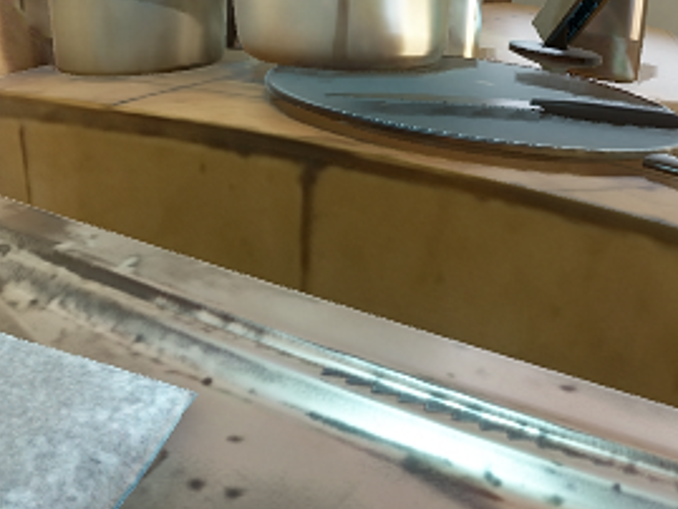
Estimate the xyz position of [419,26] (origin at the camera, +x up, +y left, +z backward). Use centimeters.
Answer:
(17.2, -6.4, -45.5)

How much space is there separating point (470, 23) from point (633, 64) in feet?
0.632

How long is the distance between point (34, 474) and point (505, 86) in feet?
1.394

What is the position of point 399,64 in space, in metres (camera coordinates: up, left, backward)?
(0.144, -0.048, -0.464)

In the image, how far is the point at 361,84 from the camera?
0.430 m

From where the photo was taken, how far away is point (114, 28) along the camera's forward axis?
0.487 m

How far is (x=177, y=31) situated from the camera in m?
0.510

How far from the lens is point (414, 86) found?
17.04 inches

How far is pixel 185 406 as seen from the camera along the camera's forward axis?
0.603 feet

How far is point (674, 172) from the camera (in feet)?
1.013

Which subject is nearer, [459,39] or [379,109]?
[379,109]

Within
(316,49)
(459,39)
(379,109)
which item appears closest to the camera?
(379,109)

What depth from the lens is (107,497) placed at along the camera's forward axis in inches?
5.68

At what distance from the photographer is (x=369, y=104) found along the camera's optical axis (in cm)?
37.2

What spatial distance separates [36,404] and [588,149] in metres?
0.282

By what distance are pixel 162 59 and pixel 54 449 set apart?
1.418 ft

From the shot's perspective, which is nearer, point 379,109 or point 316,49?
point 379,109
